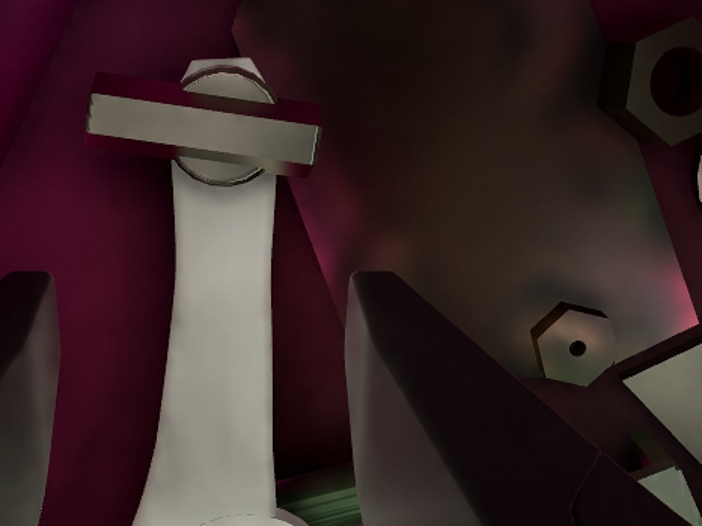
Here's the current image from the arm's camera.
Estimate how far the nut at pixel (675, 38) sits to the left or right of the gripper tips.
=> right 2.0 inches
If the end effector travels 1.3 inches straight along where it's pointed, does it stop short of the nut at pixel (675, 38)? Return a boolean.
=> false
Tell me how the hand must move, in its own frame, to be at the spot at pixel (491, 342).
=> right 1.3 inches, then down 0.6 inches, then forward 0.7 inches
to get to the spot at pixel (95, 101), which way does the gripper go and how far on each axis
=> left 0.4 inches, then up 0.8 inches, then forward 0.3 inches
